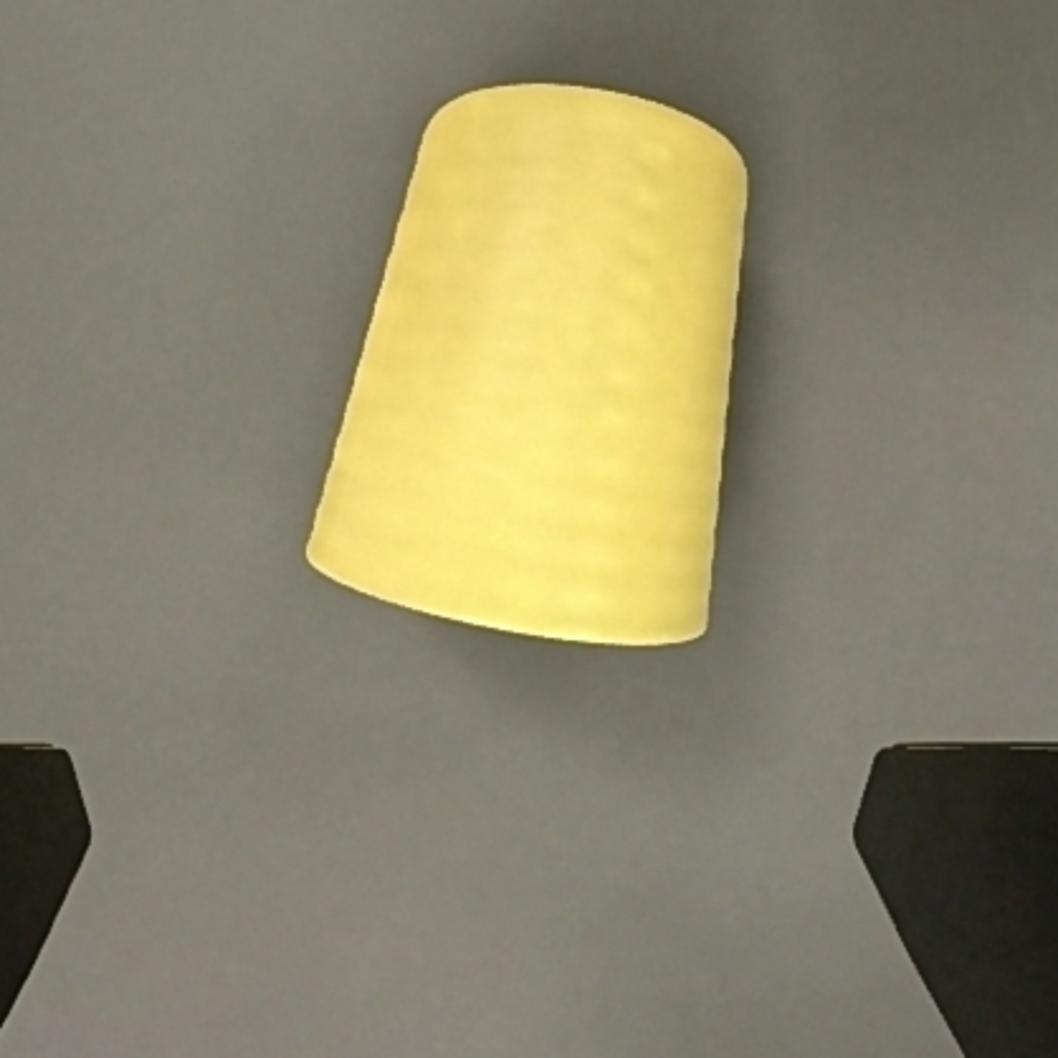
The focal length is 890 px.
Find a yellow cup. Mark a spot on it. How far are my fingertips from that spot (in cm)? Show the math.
Where the fingertips would meet: pixel (472, 790), depth ~ 8.3 cm
Yellow cup: pixel (517, 380), depth ~ 13.3 cm
Forward = object depth - fingertip depth = 13.3 - 8.3 = 5.0 cm
Right of the fingertips ~ 0.7 cm
Down from the fingertips ~ -4.7 cm
Straight-line distance = sqrt(forward**2 + right**2 + down**2) = sqrt(5.0**2 + 0.7**2 + (-4.7)**2) = 6.9 cm
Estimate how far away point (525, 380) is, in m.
0.133
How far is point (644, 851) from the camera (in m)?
0.221
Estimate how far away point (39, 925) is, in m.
0.074
